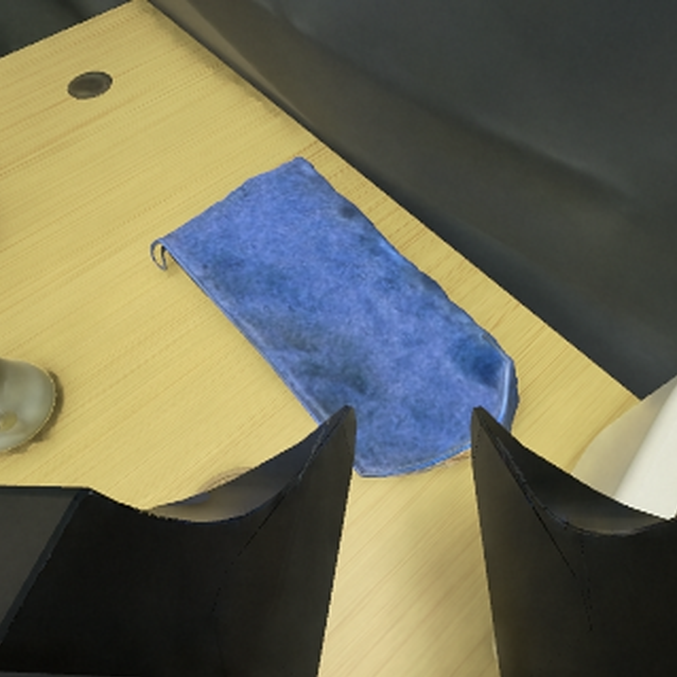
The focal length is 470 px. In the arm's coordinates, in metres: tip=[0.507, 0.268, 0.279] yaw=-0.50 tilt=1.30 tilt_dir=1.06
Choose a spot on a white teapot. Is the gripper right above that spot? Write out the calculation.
White teapot: at (9, 397)
Going straight down, the gripper lands at: (407, 515)
Gap right in the picture ≈ -0.333 m
Gap up in the picture ≈ 0.077 m
Picture right, in the arm's axes = (cos(yaw), sin(yaw)) = (cos(-0.50), sin(-0.50)) = (0.878, -0.479)
Picture up, in the arm's axes = (-sin(yaw), cos(yaw)) = (0.479, 0.878)
Move = gap right × picture right + gap up × picture up = -0.333 × (0.878, -0.479) + 0.077 × (0.479, 0.878) = (-0.255, 0.227) m
New position = tip + move = (0.507, 0.268) + (-0.255, 0.227) = (0.252, 0.495) m
Length of the move = √((-0.255)² + 0.227²) = 0.341 m
Lined up (within 0.02 m)? 0.341 ≥ 0.02, so no
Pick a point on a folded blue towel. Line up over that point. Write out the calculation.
Folded blue towel: at (406, 340)
Going straight down, the gripper lands at: (407, 515)
Gap right in the picture ≈ -0.006 m
Gap up in the picture ≈ 0.148 m
Picture right, in the arm's axes = (cos(yaw), sin(yaw)) = (cos(-0.50), sin(-0.50)) = (0.878, -0.479)
Picture up, in the arm's axes = (-sin(yaw), cos(yaw)) = (0.479, 0.878)
Move = gap right × picture right + gap up × picture up = -0.006 × (0.878, -0.479) + 0.148 × (0.479, 0.878) = (0.066, 0.133) m
New position = tip + move = (0.507, 0.268) + (0.066, 0.133) = (0.573, 0.401) m
Length of the move = √(0.066² + 0.133²) = 0.148 m
Lined up to begin with (within 0.02 m)? 0.148 ≥ 0.02, so no
